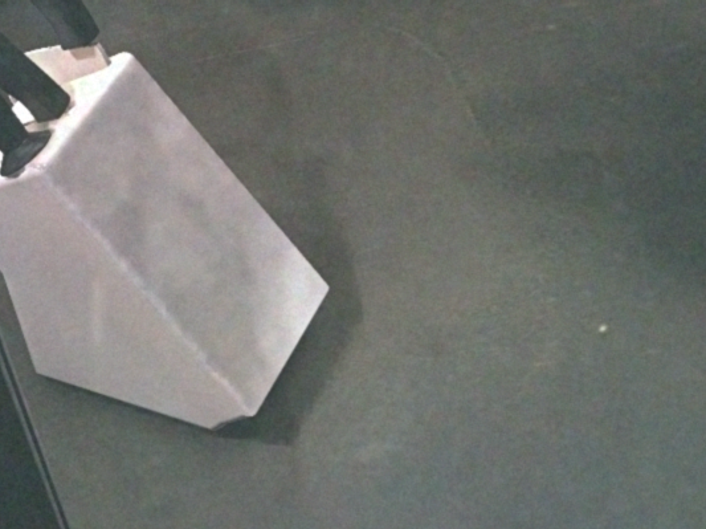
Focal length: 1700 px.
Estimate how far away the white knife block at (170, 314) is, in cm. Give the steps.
Real size: about 13.6 cm
Opposite edges: (36, 156), (255, 414)
Size in pixels = sqrt((255 - 36)^2 + (414 - 156)^2) = 338 px
Distance from the camera = focal length * real size / size in pixels = 1700 * 13.6 / 338 = 68.4 cm
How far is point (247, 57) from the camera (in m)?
0.857
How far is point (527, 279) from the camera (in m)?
0.745
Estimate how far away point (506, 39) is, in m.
0.854
